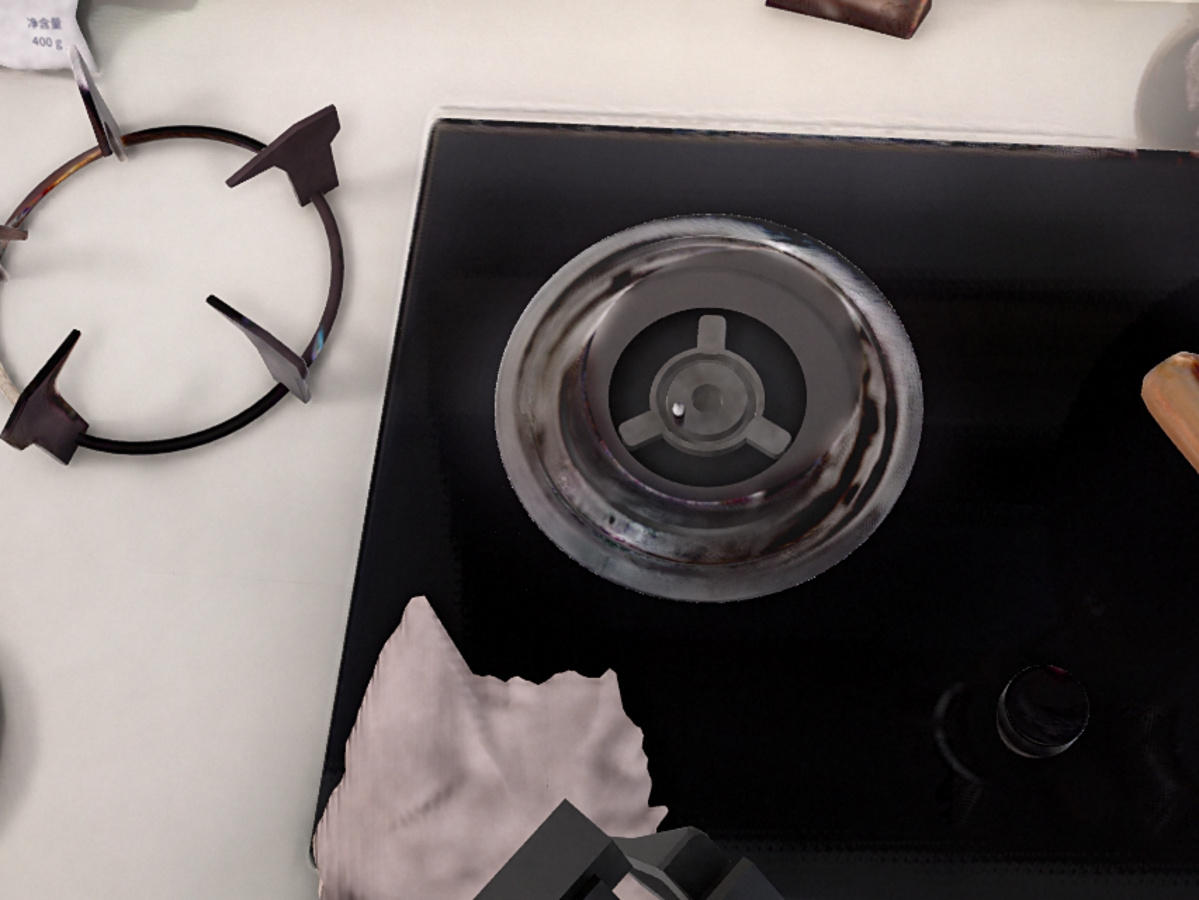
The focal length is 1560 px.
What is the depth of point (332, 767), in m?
0.73
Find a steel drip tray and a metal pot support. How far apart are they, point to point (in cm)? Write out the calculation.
Steel drip tray: pixel (543, 423), depth ≈ 79.0 cm
Metal pot support: pixel (33, 416), depth ≈ 75.6 cm
Gap across the image ≈ 24.5 cm
Depth gap = 79.0 - 75.6 = 3.4 cm
Distance = √(gap across the image² + depth gap²) = √(24.5² + 3.4²) = 24.7 cm
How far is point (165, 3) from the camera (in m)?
0.92
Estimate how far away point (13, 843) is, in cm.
72.8
